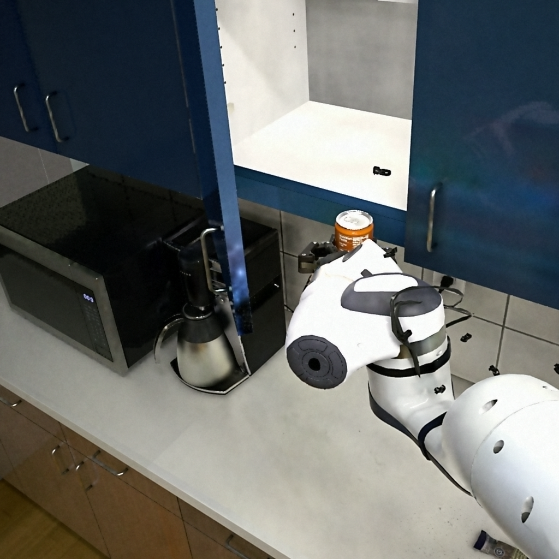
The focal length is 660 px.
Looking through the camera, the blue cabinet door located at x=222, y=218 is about 2.7 ft away.
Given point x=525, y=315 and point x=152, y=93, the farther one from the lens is point x=525, y=315.
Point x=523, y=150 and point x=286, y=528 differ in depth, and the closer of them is point x=523, y=150.
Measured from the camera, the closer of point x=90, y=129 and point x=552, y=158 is point x=552, y=158.
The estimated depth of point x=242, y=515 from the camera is 4.4 ft.
